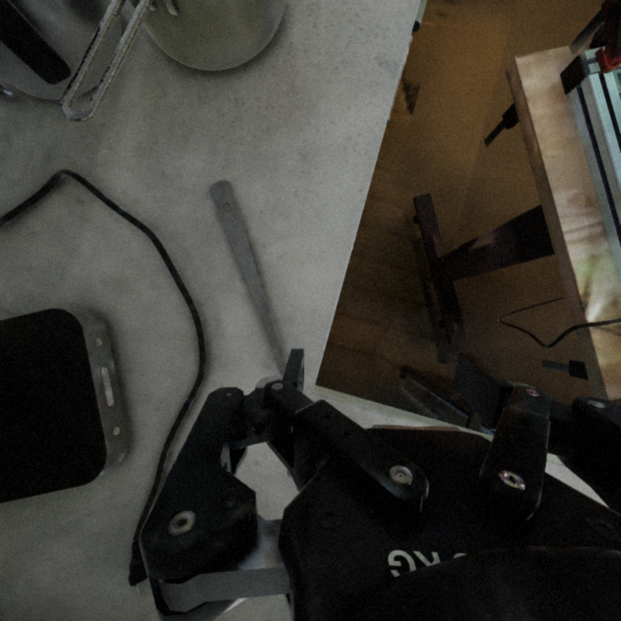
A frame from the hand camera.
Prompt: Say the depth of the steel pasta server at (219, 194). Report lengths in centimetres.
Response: About 29.9 cm

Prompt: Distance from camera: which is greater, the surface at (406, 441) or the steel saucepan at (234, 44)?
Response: The steel saucepan at (234, 44)

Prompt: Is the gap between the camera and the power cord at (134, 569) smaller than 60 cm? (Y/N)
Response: Y

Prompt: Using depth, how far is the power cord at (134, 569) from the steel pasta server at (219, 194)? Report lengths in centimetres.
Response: About 39.5 cm

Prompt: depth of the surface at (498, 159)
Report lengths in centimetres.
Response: About 120.0 cm

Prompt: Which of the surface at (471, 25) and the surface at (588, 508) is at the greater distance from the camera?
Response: The surface at (471, 25)

